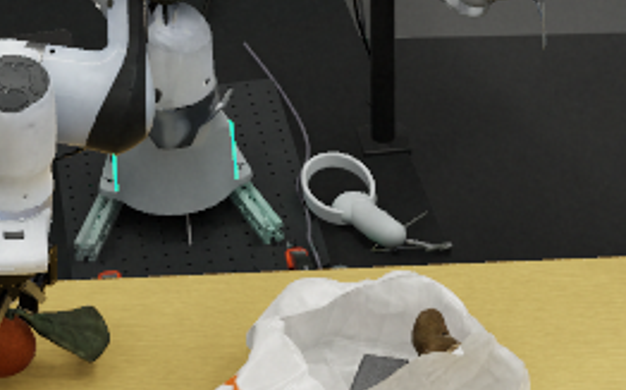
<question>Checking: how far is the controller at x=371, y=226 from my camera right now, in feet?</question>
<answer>Close to 8.7 feet.</answer>
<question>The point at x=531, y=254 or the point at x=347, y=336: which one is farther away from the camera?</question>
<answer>The farther one is the point at x=531, y=254.</answer>
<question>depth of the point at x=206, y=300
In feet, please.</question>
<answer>Roughly 8.0 feet.</answer>
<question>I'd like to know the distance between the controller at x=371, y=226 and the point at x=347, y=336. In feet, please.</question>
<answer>It comes to 1.2 feet.</answer>
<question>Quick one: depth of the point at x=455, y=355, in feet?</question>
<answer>Somewhere near 6.6 feet.</answer>
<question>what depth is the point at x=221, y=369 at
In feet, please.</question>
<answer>Estimated at 7.6 feet.</answer>
